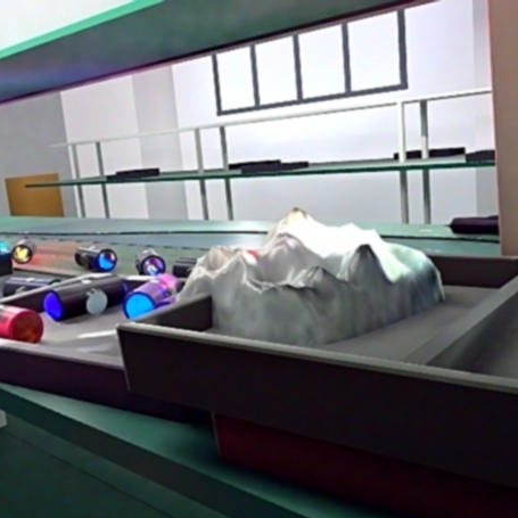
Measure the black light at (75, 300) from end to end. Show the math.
Actual size ~ 11.1 cm
Opposite edges: (44, 307), (126, 289)
Size in pixels = sqrt((126 - 44)**2 + (307 - 289)**2) = 84 px
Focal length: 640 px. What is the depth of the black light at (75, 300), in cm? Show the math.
Distance = focal length * actual size / size in pixels = 640 * 11.1 / 84 = 84.6 cm
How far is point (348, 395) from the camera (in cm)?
34.1
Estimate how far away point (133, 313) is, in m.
0.752
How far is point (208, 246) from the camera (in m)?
1.421
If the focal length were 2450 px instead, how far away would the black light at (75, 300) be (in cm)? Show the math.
Distance = focal length * actual size / size in pixels = 2450 * 11.1 / 84 = 323.8 cm
